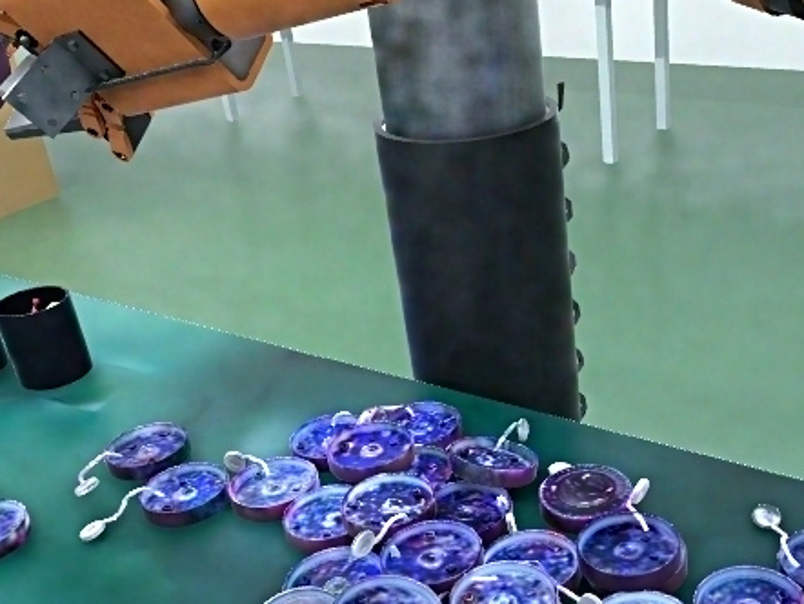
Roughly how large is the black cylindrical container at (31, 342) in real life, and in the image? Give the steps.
Physical size ≈ 9.3 cm
Edges: (26, 289), (59, 387)
Size in the image = √((59 − 26)² + (387 − 289)²) = 103 px
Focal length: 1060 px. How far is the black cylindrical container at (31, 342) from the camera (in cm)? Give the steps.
Depth = focal length × physical size / size in the image = 1060 × 9.3 / 103 = 95.7 cm
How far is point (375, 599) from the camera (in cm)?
58.8
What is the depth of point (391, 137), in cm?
84.9
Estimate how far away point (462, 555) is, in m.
0.628
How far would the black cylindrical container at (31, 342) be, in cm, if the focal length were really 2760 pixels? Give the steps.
Depth = focal length × physical size / size in the image = 2760 × 9.3 / 103 = 249.2 cm
